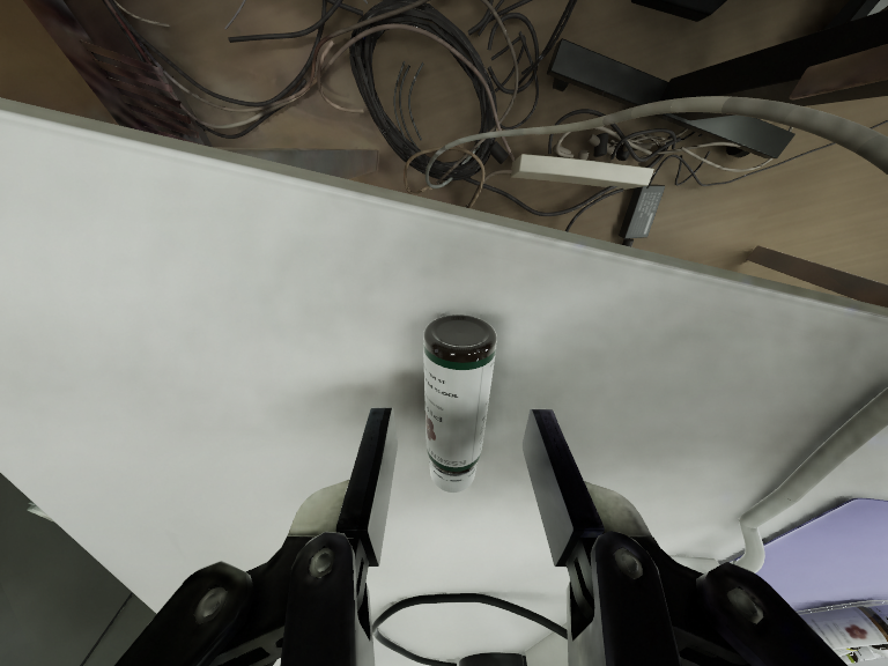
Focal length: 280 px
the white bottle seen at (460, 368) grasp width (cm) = 2.3
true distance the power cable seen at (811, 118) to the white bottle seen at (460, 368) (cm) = 22.7
